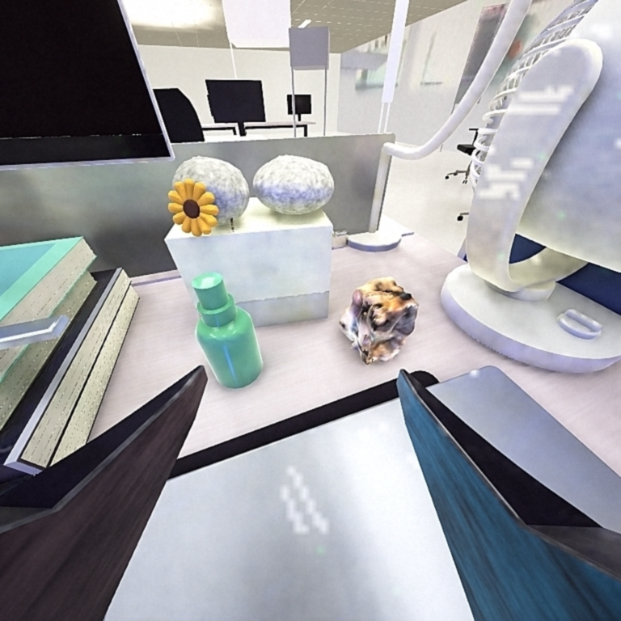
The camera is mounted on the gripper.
Question: Work out how far the white box at (x=307, y=309) is from the point at (x=81, y=73).
(A) 10.8 centimetres (B) 23.2 centimetres
Answer: B

Question: I want the one farther from the camera, the white fan at (x=525, y=173) or the white box at (x=307, y=309).
(A) the white box (B) the white fan
Answer: A

Question: What's the range from the camera to the black book at (x=43, y=399)?
(A) 16.6 centimetres (B) 11.0 centimetres (C) 25.1 centimetres (D) 7.3 centimetres
Answer: A

Question: Assess if the point at (x=470, y=221) is at a larger distance from the camera than the point at (x=440, y=547).
(A) No (B) Yes
Answer: B

